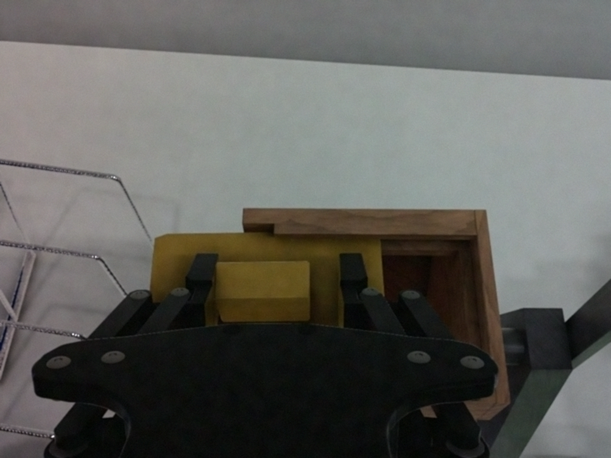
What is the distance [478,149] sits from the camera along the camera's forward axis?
41.3cm

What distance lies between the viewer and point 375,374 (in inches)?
4.99

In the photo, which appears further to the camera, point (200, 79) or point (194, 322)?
point (200, 79)

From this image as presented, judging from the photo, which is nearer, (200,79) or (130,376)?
(130,376)

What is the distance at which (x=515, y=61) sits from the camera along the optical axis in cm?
43.4

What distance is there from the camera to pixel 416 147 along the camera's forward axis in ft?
1.36

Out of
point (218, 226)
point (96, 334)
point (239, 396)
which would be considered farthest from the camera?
point (218, 226)

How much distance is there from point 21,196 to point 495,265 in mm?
278

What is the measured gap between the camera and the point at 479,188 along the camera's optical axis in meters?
0.40

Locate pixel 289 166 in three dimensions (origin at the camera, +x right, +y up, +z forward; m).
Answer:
(-0.010, 0.038, 0.408)

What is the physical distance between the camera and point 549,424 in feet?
1.12

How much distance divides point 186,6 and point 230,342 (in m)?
0.32

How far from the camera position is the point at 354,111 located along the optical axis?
1.396 feet

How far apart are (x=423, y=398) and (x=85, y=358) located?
0.07 m

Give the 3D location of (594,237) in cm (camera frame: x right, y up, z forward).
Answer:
(16.5, -0.5, 38.7)

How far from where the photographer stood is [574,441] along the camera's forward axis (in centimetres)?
33.7

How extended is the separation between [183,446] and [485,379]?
56mm
